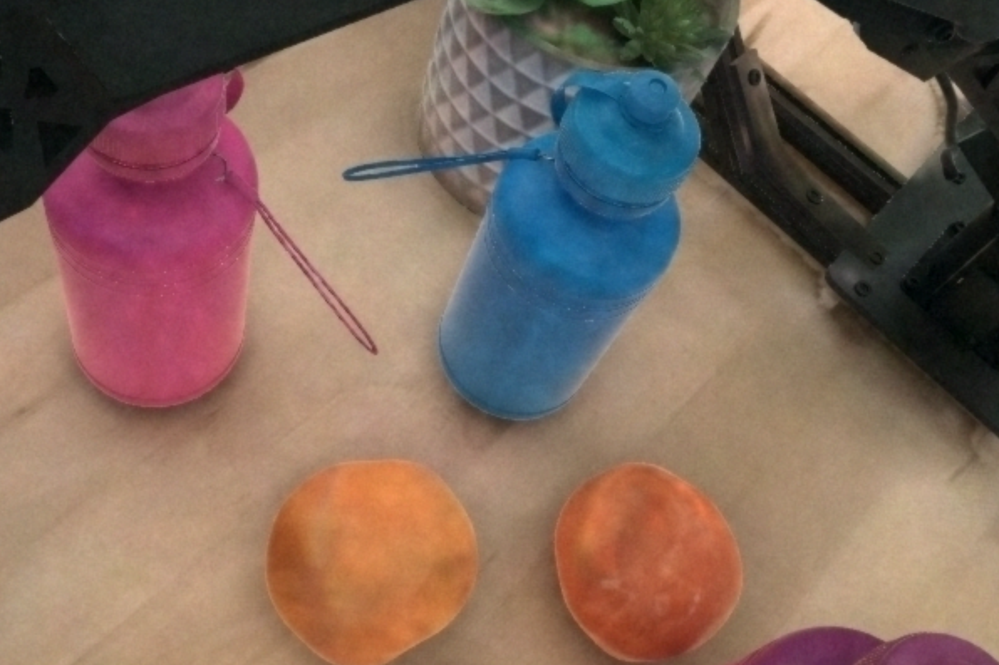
Question: Teleop here, how wide is the red orange fruit at (614,538) so I can set the jaws? Tell me briefly.
Answer: It's about 7.0 centimetres across.

Question: need width of the orange fruit at (409,561)
Tell me briefly.
Answer: Around 7.5 centimetres across.

Question: How far is the orange fruit at (409,561) from where the picture was taken? Tell me briefly.
Answer: The camera is 37.3 centimetres from the orange fruit at (409,561).

Question: In terms of distance to the camera, which is greater: the pink water bottle at (146,245) or the blue water bottle at (493,332)? Tell me briefly.
Answer: The blue water bottle is further.

